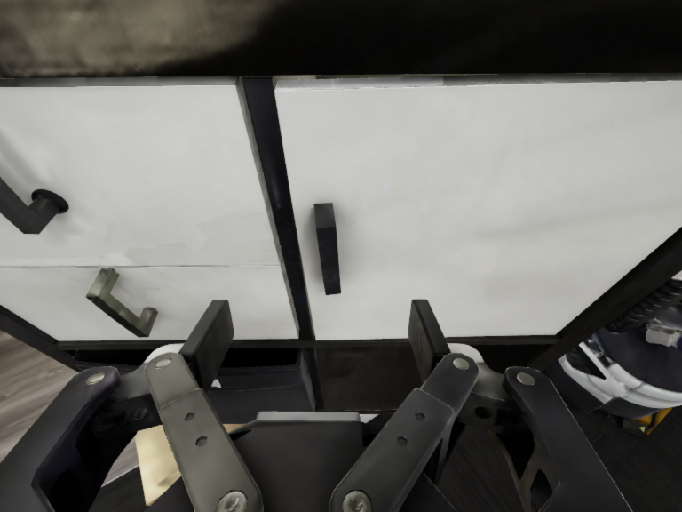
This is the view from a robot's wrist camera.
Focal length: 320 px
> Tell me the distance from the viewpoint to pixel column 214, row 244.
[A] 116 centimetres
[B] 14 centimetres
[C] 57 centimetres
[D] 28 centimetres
D
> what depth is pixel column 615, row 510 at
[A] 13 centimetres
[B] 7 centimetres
B
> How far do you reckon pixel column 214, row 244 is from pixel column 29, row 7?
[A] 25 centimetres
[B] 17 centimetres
B
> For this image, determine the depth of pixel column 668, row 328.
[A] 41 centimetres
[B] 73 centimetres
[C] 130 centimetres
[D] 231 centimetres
C
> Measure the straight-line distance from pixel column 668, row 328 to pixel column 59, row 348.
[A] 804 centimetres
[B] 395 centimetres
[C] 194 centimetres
C
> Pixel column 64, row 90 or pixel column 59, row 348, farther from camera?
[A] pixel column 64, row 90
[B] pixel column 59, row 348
B
